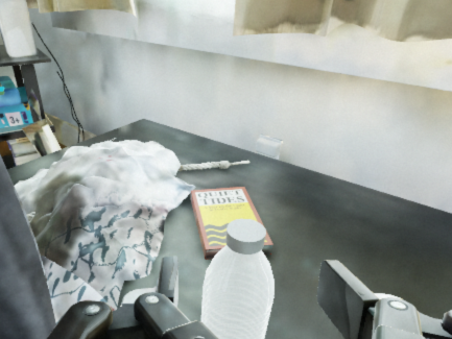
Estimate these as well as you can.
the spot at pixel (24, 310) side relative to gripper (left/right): Left
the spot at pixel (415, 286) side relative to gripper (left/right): Right
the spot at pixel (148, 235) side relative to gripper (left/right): Left
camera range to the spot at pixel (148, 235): 553mm
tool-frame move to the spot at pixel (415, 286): Right by 294mm, down by 162mm, forward by 294mm
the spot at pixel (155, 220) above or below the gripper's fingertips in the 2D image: Above
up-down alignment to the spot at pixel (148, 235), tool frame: Down by 115mm
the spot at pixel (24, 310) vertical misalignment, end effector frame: Down by 27mm
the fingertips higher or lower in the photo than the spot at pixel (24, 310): Higher
